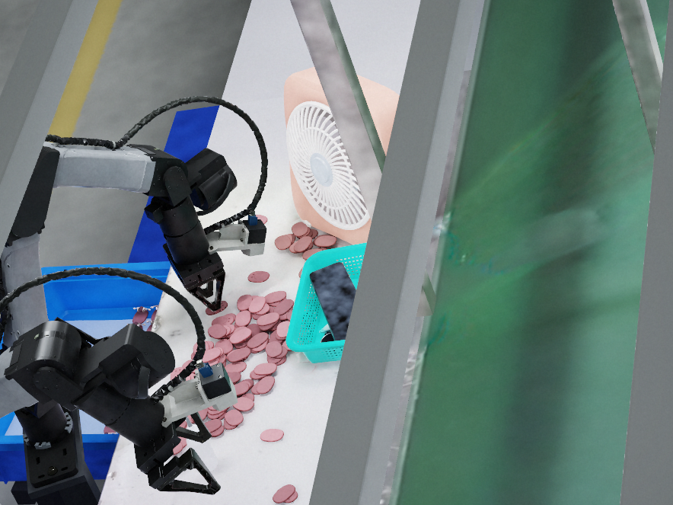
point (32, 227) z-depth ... 3.43 meters
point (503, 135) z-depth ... 3.89 meters
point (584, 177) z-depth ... 3.75 meters
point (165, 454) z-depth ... 2.95 meters
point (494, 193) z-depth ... 3.78 meters
